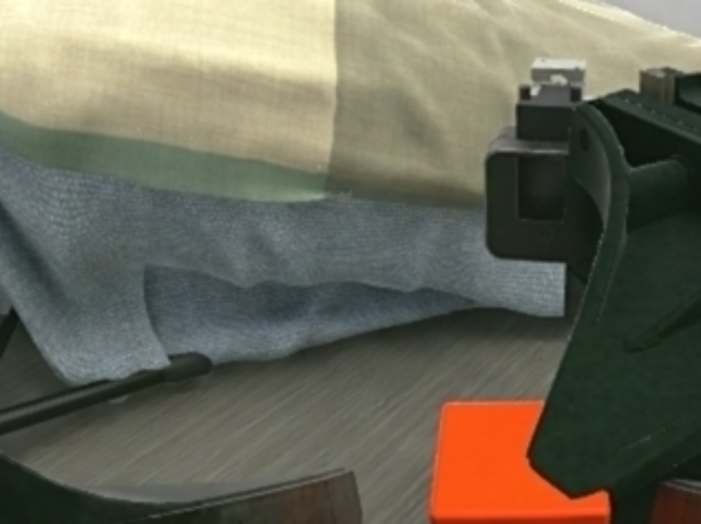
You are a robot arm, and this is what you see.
The spot at (x=124, y=82) is at a depth of 26.8 cm.
The camera sees the spot at (x=456, y=91) at a depth of 34.2 cm.
Relative to the camera, the black stand @ (x=111, y=390) sits at a depth of 38.2 cm.
From where the picture was taken, the spot at (x=531, y=507) is about 9.7 cm away.
The z-distance from the camera to the spot at (x=688, y=277) is 13.6 cm.
The depth of the spot at (x=208, y=326) is 41.8 cm.
The distance between the camera and the spot at (x=281, y=138) comes out to 30.6 cm.
Measured from the camera, the spot at (x=304, y=109) is 30.5 cm away.
